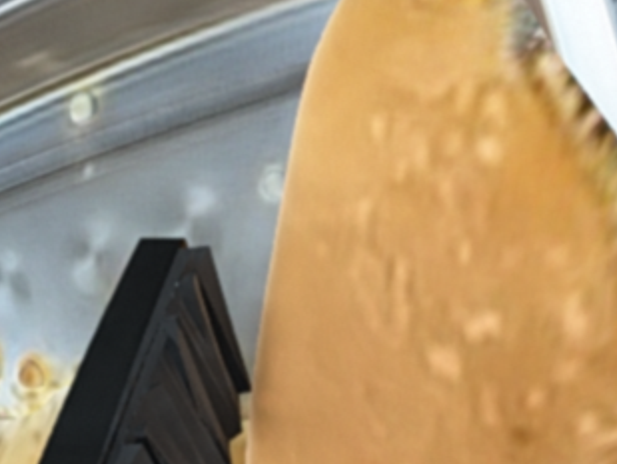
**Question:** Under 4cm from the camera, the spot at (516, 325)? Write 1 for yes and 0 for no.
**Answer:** 0

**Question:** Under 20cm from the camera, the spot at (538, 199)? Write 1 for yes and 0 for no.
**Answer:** 1

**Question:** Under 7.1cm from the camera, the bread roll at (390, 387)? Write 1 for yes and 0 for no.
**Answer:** 0

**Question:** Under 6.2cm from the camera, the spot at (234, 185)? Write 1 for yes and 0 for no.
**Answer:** 0

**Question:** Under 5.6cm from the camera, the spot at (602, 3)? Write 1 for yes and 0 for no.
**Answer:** 0

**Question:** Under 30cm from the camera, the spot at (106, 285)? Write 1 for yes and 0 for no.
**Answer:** 1

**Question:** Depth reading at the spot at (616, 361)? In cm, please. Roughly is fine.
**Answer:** About 8cm

